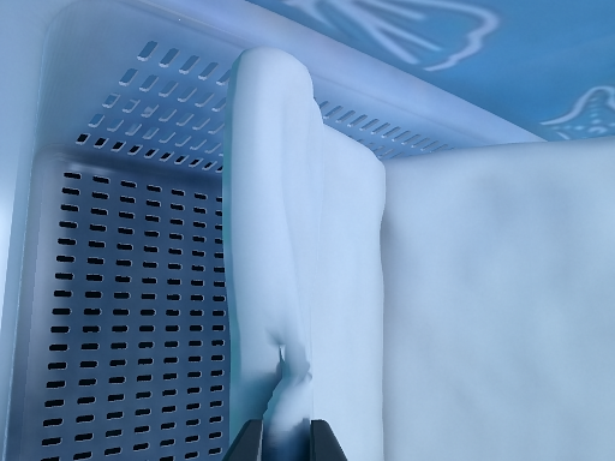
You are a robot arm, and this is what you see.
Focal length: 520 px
- How far left or right of the fingertips is the white plastic basket near x=78, y=73?
(A) 7 cm left
(B) 7 cm right
- (A) 7 cm left
- Does the TCP fall short of the white plastic basket near x=78, y=73 after 4.6 cm along its heading?
(A) Yes
(B) No
- (A) Yes
- Based on the hand-eye camera, up or down to aim at the white plastic basket near x=78, y=73?
(A) down
(B) up
- (B) up
